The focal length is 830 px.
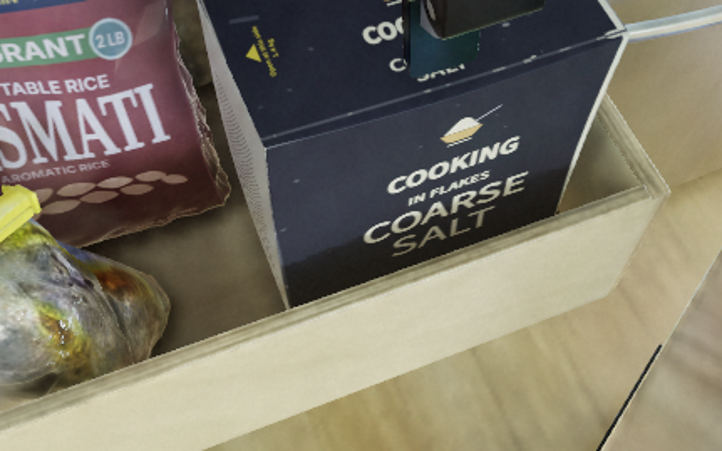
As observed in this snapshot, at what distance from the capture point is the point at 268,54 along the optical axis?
28.3 cm

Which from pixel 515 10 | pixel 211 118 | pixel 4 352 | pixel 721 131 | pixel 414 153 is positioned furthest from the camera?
pixel 721 131

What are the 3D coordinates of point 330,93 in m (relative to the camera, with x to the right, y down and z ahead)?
(-0.010, -0.044, 0.276)

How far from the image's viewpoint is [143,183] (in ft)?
1.31

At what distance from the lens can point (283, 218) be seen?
1.006 feet

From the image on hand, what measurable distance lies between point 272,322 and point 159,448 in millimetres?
102

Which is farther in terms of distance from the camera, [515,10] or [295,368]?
[295,368]

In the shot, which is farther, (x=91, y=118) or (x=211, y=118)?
(x=211, y=118)

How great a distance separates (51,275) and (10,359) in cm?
3.6

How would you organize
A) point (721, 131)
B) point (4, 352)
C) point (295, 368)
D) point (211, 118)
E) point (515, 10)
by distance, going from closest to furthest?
point (515, 10), point (4, 352), point (295, 368), point (211, 118), point (721, 131)

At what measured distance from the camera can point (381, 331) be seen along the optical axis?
0.36 metres

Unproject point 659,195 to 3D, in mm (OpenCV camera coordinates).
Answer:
(126, -13, 349)

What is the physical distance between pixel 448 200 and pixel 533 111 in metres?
0.06

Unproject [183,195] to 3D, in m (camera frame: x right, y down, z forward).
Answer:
(-0.088, -0.015, 0.420)

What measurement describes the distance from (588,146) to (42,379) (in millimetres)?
258

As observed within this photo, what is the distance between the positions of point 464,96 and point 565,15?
1.99 inches

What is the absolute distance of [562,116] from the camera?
323mm

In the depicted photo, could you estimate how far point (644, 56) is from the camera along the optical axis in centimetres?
103.6

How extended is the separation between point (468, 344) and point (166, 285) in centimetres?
15.6

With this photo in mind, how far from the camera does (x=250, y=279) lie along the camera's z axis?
431 mm

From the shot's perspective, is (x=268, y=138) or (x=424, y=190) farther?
(x=424, y=190)

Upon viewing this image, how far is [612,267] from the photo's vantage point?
1.322 feet

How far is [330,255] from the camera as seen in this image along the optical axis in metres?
0.35
